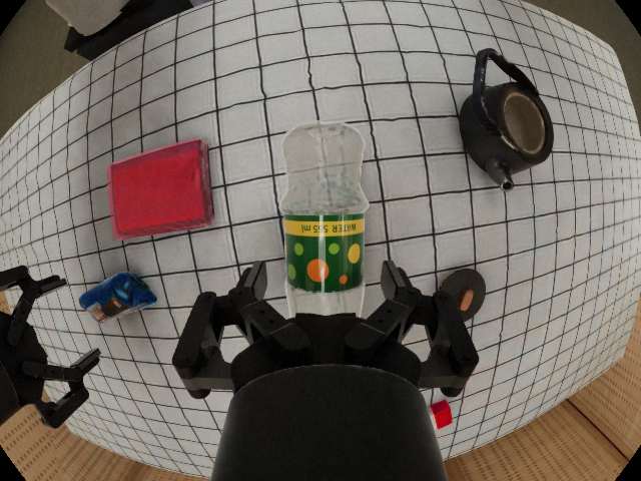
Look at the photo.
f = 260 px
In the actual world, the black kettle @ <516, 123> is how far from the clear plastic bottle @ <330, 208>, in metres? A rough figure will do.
0.24
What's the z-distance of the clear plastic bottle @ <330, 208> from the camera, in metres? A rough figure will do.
0.17
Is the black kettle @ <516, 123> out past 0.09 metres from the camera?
Yes.
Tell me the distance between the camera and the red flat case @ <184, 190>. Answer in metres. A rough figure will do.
0.22
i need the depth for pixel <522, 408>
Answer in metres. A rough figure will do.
0.28
